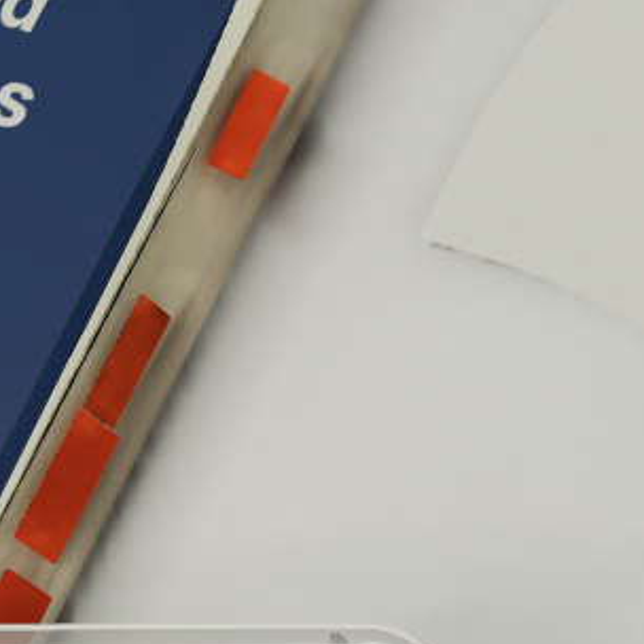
### Report the depth value at the spot at column 634, row 325. In mm, please.
595 mm.

### Report the depth value at the spot at column 153, row 22. In mm, please.
613 mm.

### Report the depth value at the spot at column 193, row 354. In mm, please.
626 mm.

